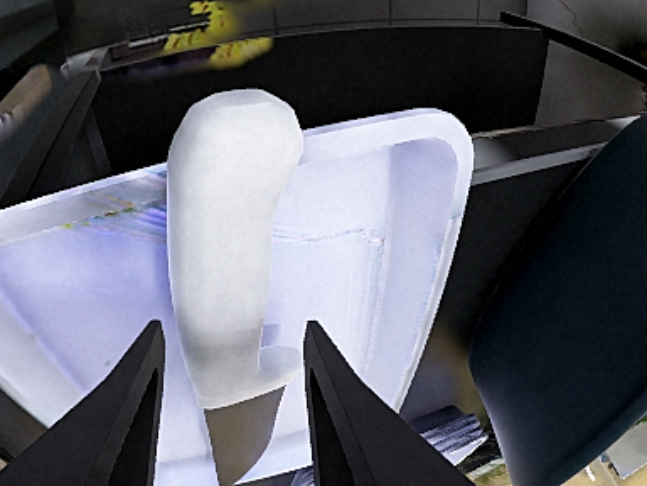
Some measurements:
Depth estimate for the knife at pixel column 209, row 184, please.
84 millimetres.
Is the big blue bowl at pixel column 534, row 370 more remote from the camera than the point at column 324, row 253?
Yes.
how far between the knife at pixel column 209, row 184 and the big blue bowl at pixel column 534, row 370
233 millimetres.
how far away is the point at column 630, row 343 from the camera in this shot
163 millimetres.
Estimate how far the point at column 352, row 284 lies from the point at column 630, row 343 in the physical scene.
160 millimetres.
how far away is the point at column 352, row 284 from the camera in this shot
209 millimetres.
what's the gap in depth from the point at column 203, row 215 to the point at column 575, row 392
100 millimetres.
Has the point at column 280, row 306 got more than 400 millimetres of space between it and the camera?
No.
